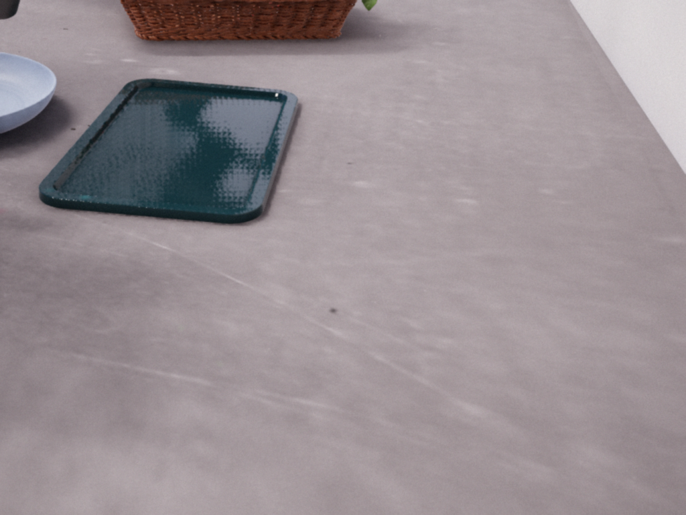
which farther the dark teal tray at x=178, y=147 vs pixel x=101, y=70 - Pixel x=101, y=70
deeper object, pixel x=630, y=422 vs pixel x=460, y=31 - Pixel x=460, y=31
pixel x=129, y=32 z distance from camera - 1.027 m
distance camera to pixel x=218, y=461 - 0.433 m
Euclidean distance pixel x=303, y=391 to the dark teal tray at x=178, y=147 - 0.330 m
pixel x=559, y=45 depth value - 1.095 m
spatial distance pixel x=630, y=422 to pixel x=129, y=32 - 0.755 m
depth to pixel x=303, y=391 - 0.483 m
